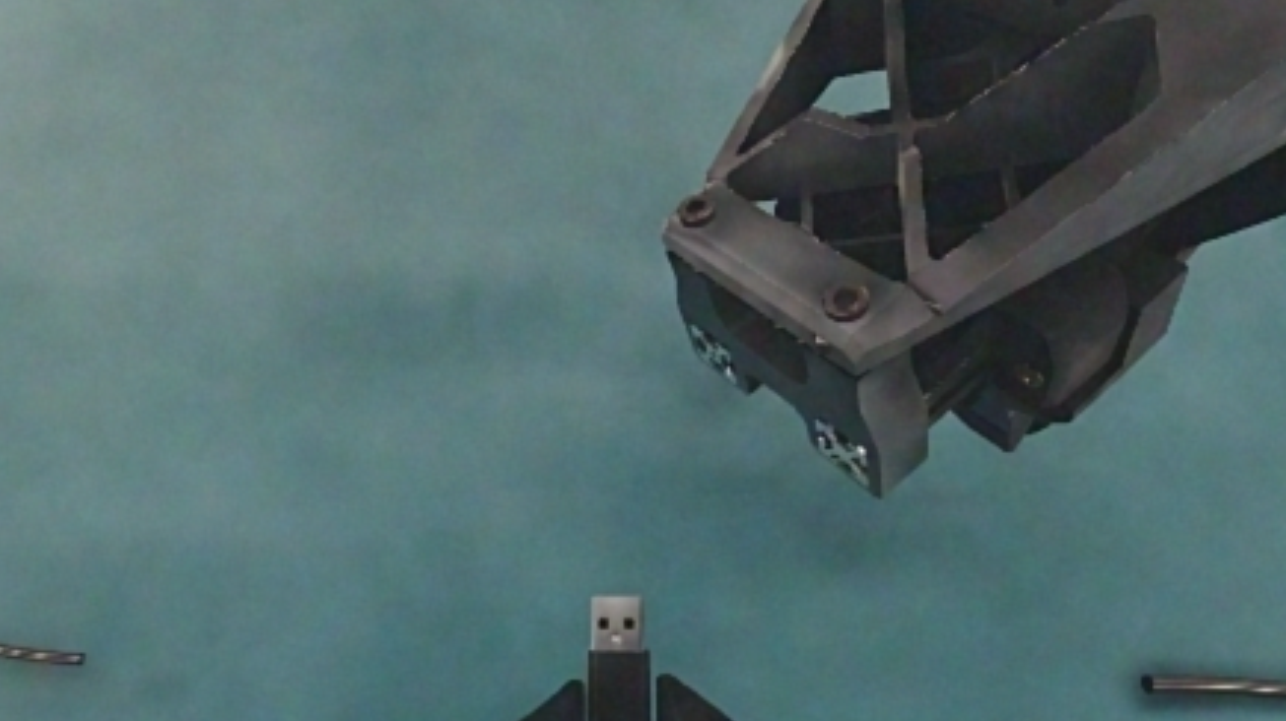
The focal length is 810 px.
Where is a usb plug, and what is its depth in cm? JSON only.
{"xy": [619, 669], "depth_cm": 18.1}
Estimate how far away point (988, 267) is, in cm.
9.9
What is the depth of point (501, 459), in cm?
25.9
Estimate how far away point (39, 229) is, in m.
0.280
